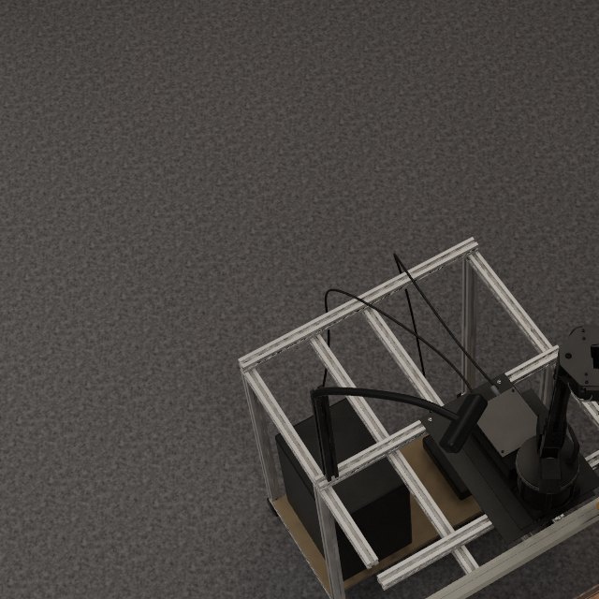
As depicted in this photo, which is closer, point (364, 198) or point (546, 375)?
point (546, 375)

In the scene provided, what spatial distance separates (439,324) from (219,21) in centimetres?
101.5

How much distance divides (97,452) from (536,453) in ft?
3.79

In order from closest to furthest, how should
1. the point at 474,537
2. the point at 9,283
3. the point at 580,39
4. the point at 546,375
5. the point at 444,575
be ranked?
the point at 474,537, the point at 546,375, the point at 444,575, the point at 9,283, the point at 580,39

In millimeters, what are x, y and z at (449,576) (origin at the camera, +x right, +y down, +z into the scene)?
(287, 528, 3061)

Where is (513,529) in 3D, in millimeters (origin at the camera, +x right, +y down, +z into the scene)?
(327, 352, 2454)

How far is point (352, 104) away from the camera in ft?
12.16

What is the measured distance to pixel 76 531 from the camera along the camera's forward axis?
3176mm

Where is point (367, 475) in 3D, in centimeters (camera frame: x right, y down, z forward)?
(11.9, 30.8, 280.1)

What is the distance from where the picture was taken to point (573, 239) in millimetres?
3456

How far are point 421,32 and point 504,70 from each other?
0.23 m

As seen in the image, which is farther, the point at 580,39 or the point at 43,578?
the point at 580,39

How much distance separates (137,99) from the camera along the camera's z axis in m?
3.77

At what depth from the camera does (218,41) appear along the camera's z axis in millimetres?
3846

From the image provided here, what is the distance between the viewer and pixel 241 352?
11.053ft

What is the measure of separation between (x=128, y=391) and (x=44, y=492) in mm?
276

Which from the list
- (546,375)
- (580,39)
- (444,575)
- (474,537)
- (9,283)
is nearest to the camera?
(474,537)

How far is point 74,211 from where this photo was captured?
11.825 ft

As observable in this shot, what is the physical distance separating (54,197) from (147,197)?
0.21m

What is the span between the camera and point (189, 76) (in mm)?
3794

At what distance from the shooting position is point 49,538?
10.406ft

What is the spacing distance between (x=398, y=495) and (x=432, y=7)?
148.4 cm

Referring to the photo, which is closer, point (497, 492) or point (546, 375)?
point (497, 492)
